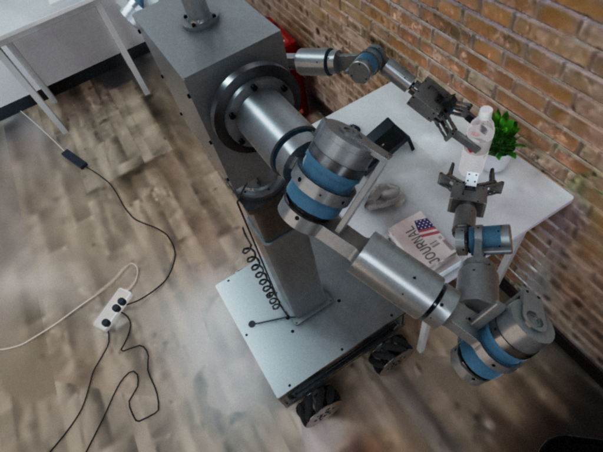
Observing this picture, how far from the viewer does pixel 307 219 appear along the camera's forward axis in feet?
1.96

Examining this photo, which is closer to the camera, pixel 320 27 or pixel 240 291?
pixel 240 291

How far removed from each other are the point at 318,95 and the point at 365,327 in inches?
66.26

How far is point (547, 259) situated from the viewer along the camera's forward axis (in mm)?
1554

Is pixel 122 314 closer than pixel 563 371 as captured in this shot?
No

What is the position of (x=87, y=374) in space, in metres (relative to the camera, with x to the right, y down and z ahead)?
(-1.031, 0.714, 2.016)

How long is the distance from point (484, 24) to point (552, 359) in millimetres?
1339

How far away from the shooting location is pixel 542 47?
1.14 m

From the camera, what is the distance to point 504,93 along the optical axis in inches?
51.96

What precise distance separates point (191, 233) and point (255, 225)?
1320 mm

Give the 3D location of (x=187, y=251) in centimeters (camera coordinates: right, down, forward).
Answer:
(-63.4, 14.3, 232.9)

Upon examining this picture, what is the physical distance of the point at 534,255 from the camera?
160.6 cm

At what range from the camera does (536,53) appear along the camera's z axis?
1151mm

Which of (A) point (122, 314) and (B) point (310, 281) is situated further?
(A) point (122, 314)

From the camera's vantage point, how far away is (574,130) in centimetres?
116.9

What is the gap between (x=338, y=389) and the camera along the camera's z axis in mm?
1792

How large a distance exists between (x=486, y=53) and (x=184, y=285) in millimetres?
1724
